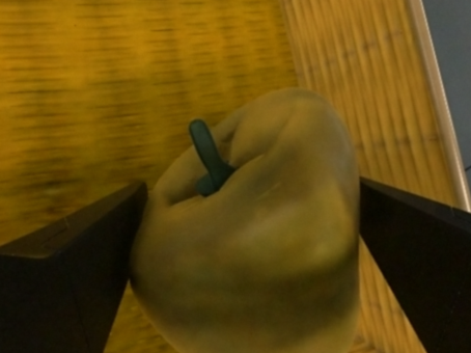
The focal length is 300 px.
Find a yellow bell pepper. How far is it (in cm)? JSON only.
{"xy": [231, 202], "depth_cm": 7.2}
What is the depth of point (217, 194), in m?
0.075
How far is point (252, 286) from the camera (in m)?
0.072
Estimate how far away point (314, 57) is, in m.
0.178
